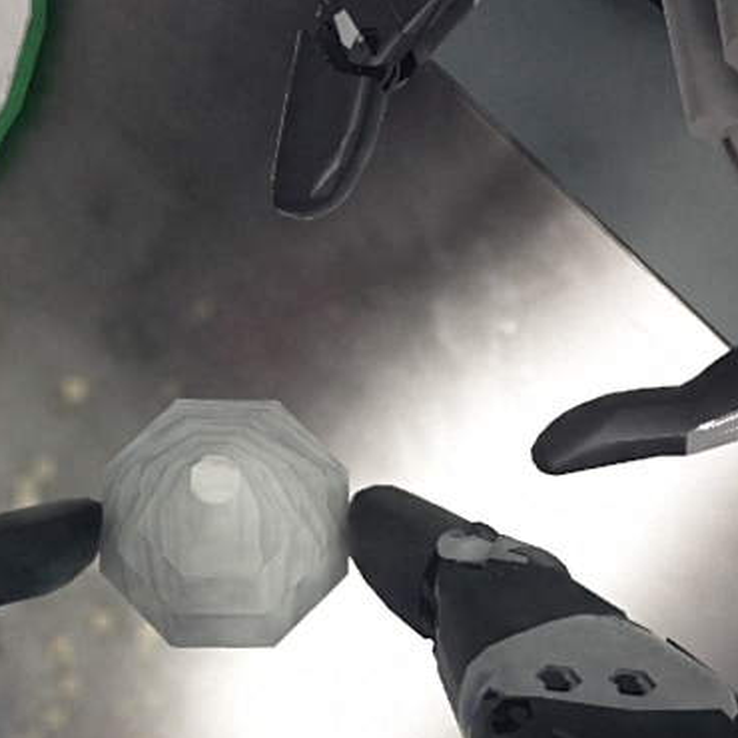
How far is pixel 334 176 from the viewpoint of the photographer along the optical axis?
16.8 cm

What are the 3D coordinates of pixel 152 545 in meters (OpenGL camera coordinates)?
(-0.025, -0.020, -0.131)

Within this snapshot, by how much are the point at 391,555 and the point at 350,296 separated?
0.136 metres

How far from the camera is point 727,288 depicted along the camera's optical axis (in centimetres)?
102.6

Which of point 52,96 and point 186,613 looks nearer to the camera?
point 186,613

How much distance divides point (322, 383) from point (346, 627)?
0.059 meters

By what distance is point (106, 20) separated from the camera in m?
0.258

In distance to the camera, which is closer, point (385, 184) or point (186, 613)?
point (186, 613)

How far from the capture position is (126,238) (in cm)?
26.4

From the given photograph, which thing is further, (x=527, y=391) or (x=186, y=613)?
(x=527, y=391)

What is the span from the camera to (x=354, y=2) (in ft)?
0.554

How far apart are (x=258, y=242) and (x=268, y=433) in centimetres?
13.9

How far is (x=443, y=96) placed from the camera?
0.864ft

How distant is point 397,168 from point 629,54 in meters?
0.791

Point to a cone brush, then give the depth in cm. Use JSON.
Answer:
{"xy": [200, 541], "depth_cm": 12.2}

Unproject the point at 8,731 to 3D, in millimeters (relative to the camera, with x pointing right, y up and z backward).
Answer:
(-88, -89, -277)

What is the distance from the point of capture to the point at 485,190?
0.266m

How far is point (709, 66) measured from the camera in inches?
5.74
